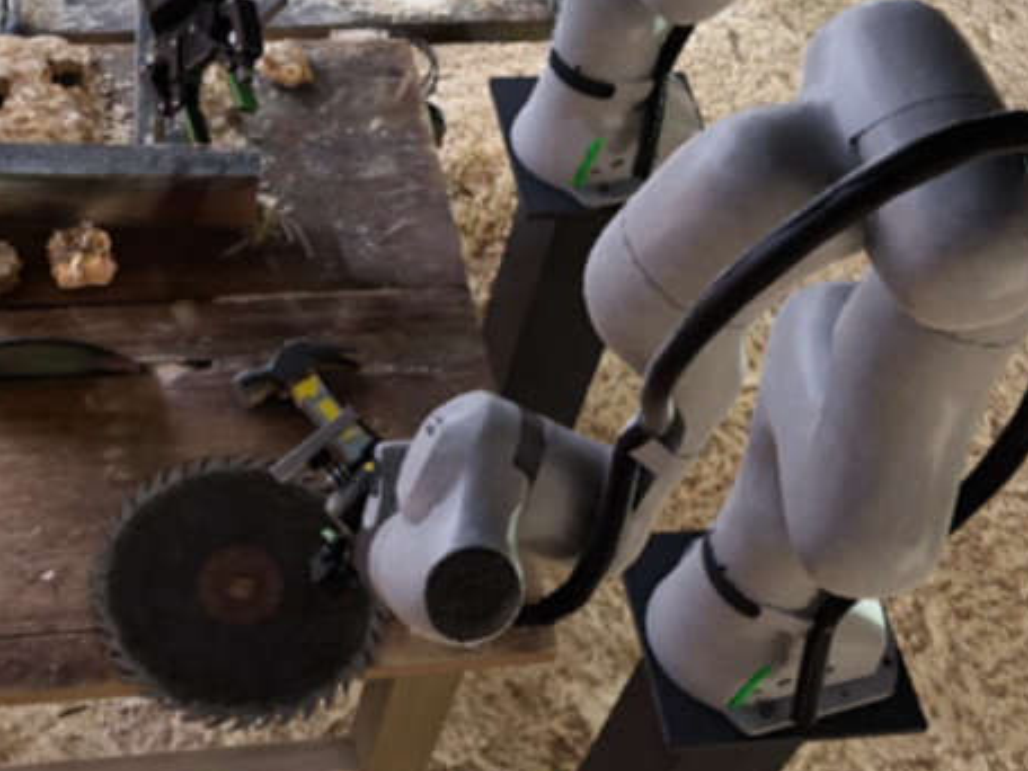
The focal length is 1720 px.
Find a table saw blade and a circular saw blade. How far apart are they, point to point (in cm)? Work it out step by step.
Table saw blade: pixel (34, 350), depth ~ 166.8 cm
Circular saw blade: pixel (190, 650), depth ~ 151.7 cm
Difference in the image plane ~ 29.8 cm
Depth difference = 166.8 - 151.7 = 15.1 cm
Distance = sqrt(difference in the image plane**2 + depth difference**2) = sqrt(29.8**2 + 15.1**2) = 33.4 cm
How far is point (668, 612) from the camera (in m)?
1.52
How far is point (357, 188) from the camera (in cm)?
188.8
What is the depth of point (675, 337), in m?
0.99
